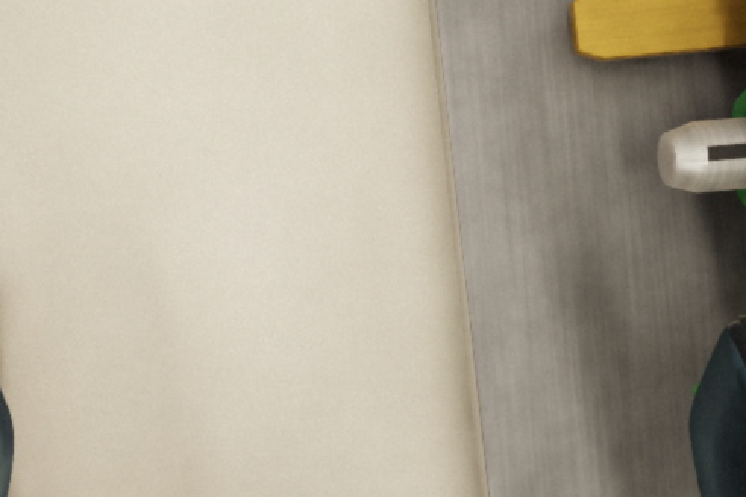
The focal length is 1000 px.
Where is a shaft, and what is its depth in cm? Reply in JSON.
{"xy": [681, 162], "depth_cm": 16.3}
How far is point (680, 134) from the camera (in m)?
0.164
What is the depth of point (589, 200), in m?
0.201
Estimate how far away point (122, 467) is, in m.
0.206
